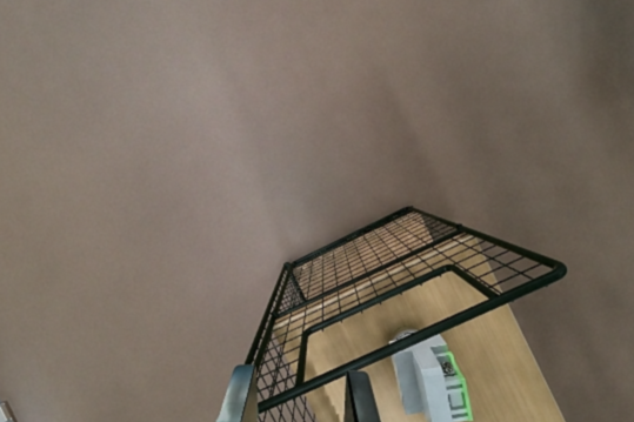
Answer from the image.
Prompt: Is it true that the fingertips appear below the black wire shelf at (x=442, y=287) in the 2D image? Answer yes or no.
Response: Yes.

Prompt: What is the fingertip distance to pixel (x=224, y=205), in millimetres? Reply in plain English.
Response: Straight-line range from the fingertips to pixel (x=224, y=205): 304 mm.

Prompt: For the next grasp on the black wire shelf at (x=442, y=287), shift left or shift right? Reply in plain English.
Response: To bring the tool in line with the black wire shelf at (x=442, y=287), nudge it right.

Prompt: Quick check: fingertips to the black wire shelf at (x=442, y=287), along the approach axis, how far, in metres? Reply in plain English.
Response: The gripper's remaining advance to be level with the black wire shelf at (x=442, y=287) is 0.116 m.

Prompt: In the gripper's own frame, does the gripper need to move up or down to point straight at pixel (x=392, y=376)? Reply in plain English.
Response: For pointing at pixel (x=392, y=376), the required vertical shift in the gripper's frame is down.

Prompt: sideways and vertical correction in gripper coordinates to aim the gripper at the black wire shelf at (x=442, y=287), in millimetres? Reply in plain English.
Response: In the gripper's frame, pointing the fingers straight at the black wire shelf at (x=442, y=287) calls for a shift of 98 mm to the right and 13 mm down.

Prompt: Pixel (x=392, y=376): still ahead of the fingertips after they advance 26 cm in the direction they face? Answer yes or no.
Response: no

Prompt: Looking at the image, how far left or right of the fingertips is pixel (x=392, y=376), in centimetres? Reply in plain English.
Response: The side offset from the fingertips to pixel (x=392, y=376) works out to 6.5 cm to the right.

